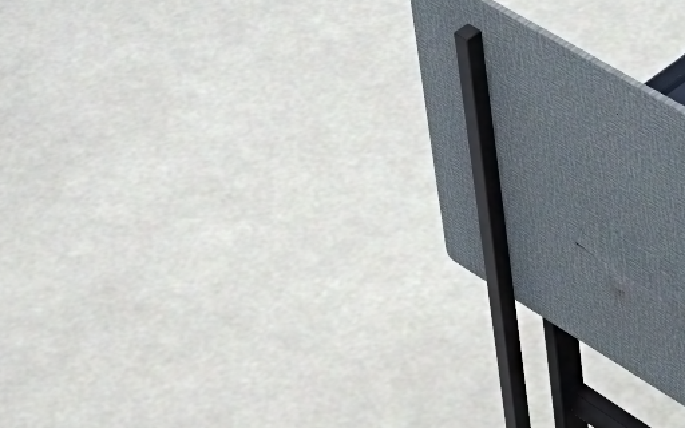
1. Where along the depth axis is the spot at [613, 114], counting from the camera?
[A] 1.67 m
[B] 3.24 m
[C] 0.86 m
B
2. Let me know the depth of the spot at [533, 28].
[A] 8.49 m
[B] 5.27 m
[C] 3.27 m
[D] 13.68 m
C
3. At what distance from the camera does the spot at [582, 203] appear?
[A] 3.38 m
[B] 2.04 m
A
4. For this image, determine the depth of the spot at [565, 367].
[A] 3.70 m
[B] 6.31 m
A
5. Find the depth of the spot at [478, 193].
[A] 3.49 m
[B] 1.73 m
A
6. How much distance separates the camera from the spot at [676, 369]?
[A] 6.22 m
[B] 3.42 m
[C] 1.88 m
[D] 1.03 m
B
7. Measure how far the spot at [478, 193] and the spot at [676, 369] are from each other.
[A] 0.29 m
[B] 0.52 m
A
